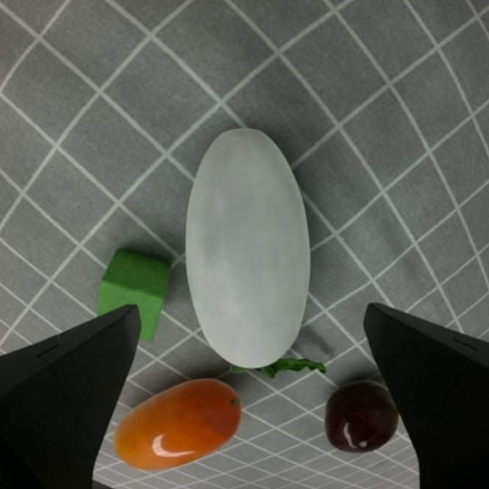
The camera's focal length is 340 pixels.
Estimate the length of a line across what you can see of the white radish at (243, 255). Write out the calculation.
True size: about 5.4 cm
Endpoints: (186, 263), (309, 247)
Size in the image = sqrt((309 - 186)^2 + (263 - 247)^2) = 124 px
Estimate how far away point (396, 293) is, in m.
0.217
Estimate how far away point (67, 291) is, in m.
0.209
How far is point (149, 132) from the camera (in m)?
0.163
